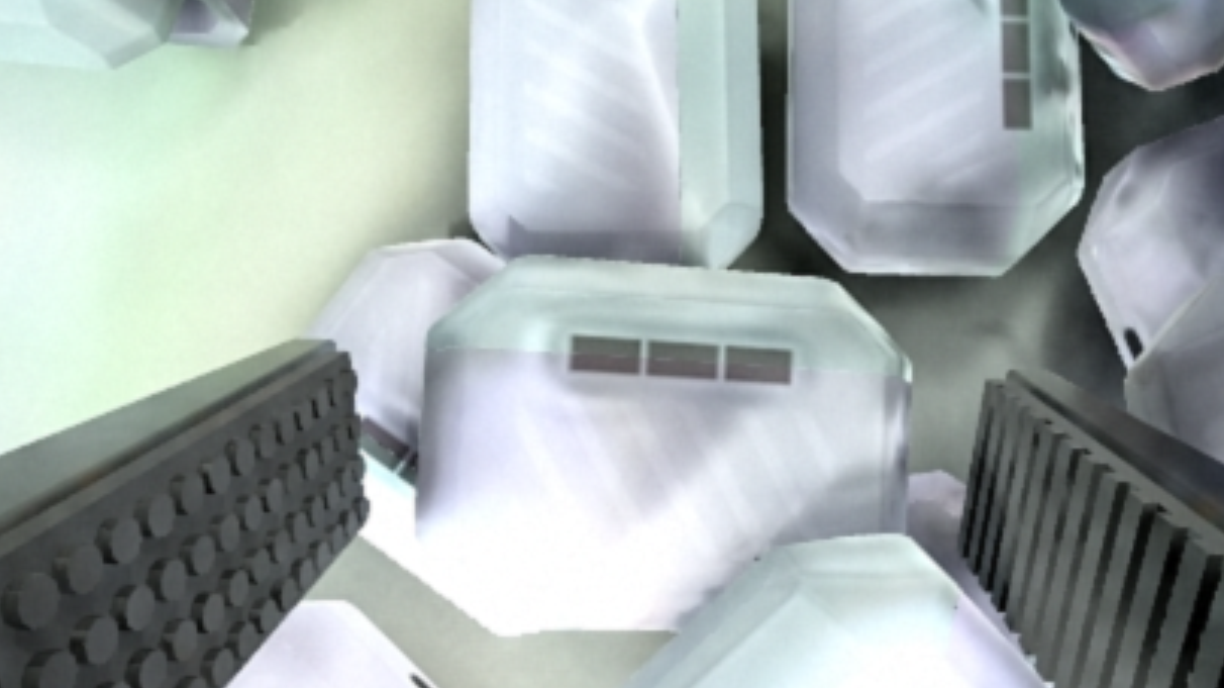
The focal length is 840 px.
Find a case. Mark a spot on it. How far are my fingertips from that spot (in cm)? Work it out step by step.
Where the fingertips would meet: at (670, 432), depth ~ 10.7 cm
Case: at (922, 80), depth ~ 12.0 cm
Ahead = object depth - fingertip depth = 12.0 - 10.7 = 1.3 cm
Right of the fingertips ~ 3.6 cm
Down from the fingertips ~ -5.1 cm
Total distance = sqrt(ahead**2 + right**2 + down**2) = sqrt(1.3**2 + 3.6**2 + (-5.1)**2) = 6.4 cm
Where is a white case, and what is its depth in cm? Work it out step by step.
Location: (771, 431)
Opposite edges: (418, 434), (908, 463)
Apparent span = sqrt((908 - 418)**2 + (463 - 434)**2) = 491 px
Physical span ~ 5.7 cm
Depth = focal length * physical span / apparent span = 840 * 5.7 / 491 = 9.8 cm
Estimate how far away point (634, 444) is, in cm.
9.3
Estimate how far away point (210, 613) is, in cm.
6.7
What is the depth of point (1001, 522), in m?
0.09
